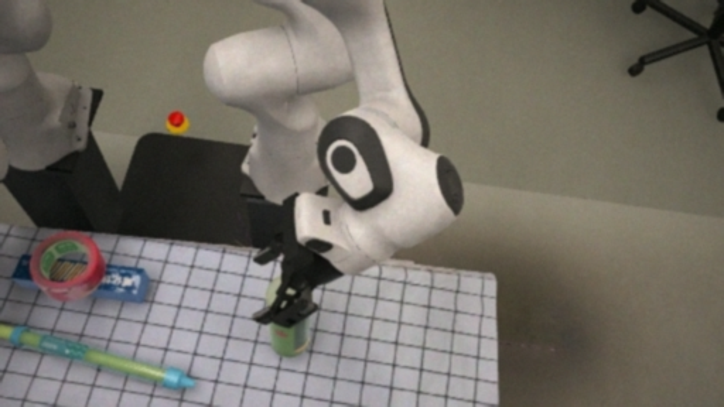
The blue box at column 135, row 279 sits one thousand seventy-five millimetres from the camera.
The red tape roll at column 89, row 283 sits one thousand thirty-three millimetres from the camera.
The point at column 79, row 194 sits one thousand three hundred sixteen millimetres from the camera.
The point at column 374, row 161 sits six hundred ninety-six millimetres from the camera.
